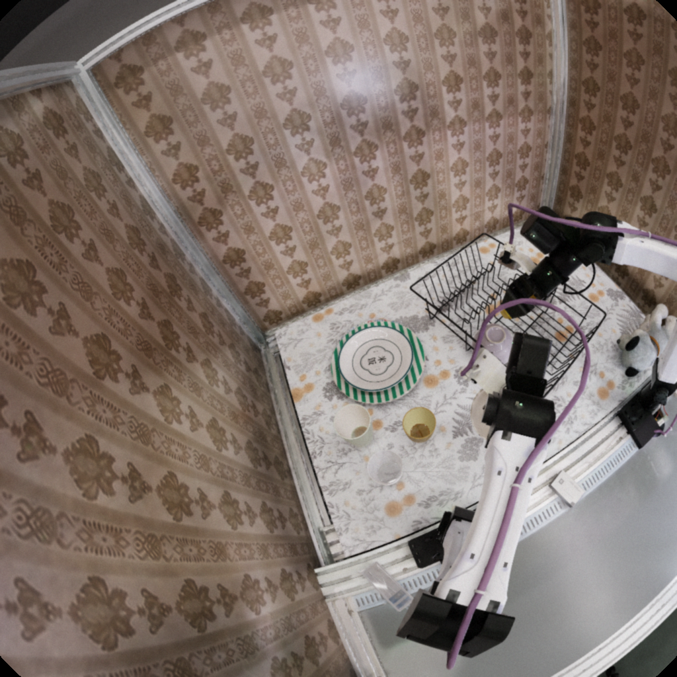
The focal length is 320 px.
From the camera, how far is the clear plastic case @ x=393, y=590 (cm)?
about 51.5 centimetres
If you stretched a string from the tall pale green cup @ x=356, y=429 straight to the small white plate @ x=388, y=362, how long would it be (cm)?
about 19.1 centimetres
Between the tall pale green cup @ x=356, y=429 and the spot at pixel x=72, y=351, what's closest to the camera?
the spot at pixel x=72, y=351
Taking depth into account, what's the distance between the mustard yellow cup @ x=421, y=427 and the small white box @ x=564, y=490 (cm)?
about 38.3 centimetres
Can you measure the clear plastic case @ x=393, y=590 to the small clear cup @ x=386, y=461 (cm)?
about 30.3 centimetres
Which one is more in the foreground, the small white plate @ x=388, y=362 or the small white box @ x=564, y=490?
the small white box
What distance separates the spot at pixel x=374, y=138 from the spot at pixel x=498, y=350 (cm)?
about 60.5 centimetres
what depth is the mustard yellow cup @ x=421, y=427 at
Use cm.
about 72.7 centimetres
